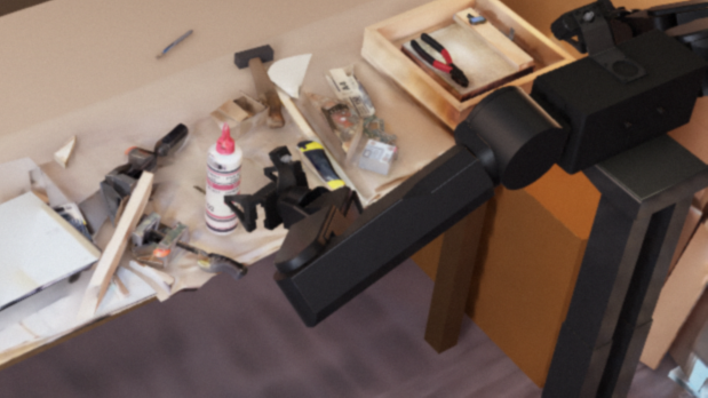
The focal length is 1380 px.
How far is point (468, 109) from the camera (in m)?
2.706
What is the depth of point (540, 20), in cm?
366.4
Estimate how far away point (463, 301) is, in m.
3.407
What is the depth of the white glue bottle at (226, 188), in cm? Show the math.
True span ≈ 6.0 cm
Opposite edges: (205, 188), (240, 189)
Apparent span = √((240 - 205)² + (189 - 188)²) = 35 px
Depth = focal length × true span / apparent span = 1380 × 6.0 / 35 = 236.6 cm
